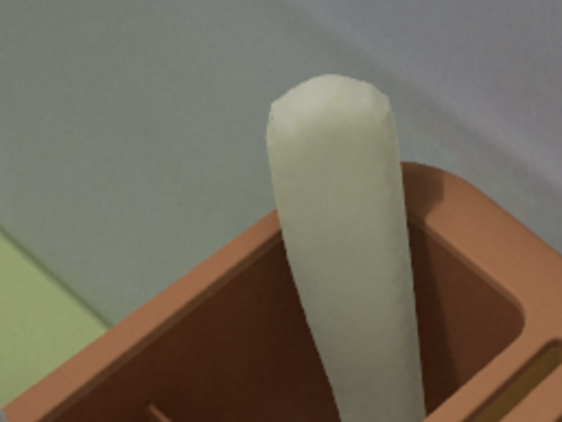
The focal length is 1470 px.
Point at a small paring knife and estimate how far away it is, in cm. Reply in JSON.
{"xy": [364, 256], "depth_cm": 28.2}
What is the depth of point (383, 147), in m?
0.27
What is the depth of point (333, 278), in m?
0.28
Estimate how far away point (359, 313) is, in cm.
29.3
